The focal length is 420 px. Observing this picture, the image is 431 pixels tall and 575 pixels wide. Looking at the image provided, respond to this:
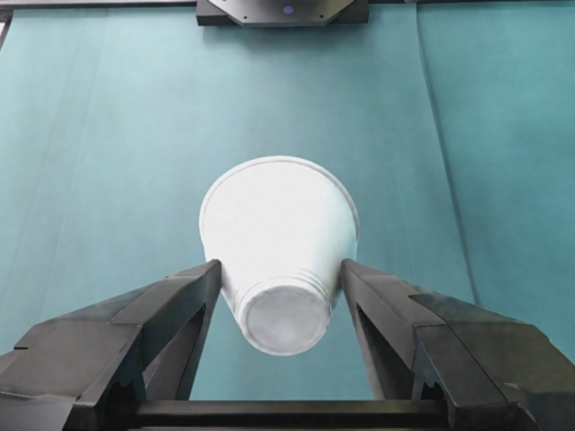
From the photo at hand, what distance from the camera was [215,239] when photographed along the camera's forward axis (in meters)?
0.18

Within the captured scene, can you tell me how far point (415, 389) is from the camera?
9.4cm

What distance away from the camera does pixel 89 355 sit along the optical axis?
8.4 centimetres

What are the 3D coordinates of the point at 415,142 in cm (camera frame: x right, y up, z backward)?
(12.1, 6.9, -40.1)

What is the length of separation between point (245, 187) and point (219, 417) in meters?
0.11

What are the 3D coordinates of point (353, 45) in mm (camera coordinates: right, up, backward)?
(72, 185, -459)

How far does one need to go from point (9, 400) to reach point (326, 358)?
0.861 feet

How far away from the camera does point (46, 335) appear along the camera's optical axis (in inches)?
3.51

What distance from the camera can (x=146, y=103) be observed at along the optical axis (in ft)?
1.39

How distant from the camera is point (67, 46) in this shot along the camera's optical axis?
1.512ft

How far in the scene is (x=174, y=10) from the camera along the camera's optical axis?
48.0 cm

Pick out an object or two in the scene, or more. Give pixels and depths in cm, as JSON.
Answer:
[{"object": "white cup", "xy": [288, 297], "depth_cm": 14.4}]

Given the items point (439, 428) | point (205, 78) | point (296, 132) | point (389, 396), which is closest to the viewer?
point (439, 428)

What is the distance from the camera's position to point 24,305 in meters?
0.33

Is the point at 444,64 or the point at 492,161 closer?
the point at 492,161

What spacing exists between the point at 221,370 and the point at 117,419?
23.7 centimetres

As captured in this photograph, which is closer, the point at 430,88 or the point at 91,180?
the point at 91,180

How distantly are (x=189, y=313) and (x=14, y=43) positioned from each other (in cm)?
48.7
